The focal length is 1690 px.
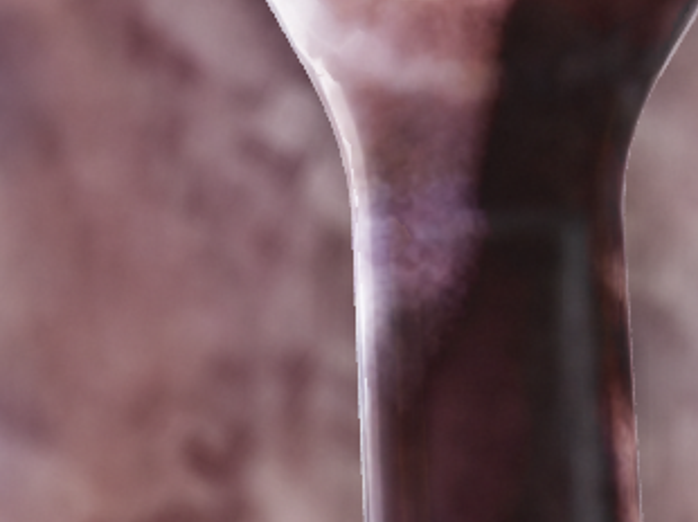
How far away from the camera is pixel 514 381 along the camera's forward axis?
90 mm

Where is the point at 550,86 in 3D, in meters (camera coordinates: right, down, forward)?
(0.011, -0.009, 0.091)

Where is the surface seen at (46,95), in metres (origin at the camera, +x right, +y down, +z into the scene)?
(-0.021, -0.012, 0.124)

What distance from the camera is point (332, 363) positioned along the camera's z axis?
0.415 ft

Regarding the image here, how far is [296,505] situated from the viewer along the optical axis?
12.5cm

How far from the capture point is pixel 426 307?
9.1cm

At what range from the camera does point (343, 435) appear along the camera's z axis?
0.411ft

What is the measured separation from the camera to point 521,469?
0.294 ft

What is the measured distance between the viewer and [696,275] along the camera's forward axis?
11.9 cm

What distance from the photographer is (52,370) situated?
123 millimetres

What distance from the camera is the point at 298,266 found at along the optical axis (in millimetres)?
127

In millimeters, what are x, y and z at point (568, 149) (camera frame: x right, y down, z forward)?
(12, -6, 91)
